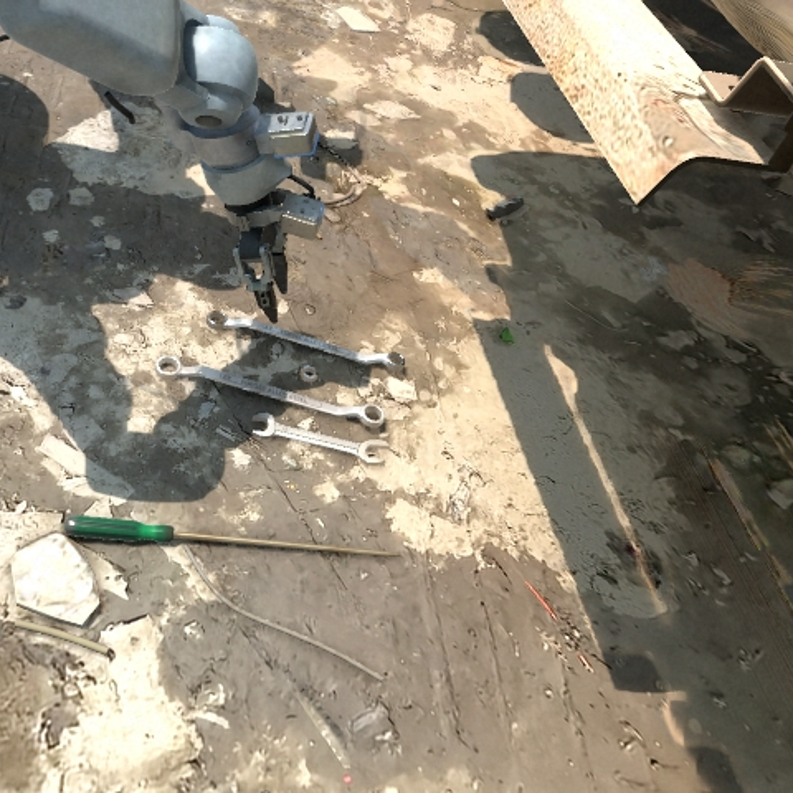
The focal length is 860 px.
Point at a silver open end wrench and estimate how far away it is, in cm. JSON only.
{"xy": [334, 443], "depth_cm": 104.4}
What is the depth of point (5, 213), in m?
1.196
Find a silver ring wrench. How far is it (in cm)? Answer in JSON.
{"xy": [342, 410], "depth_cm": 107.8}
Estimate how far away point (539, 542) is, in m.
1.021
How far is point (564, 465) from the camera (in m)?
1.111
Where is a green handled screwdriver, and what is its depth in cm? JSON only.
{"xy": [83, 522], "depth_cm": 88.5}
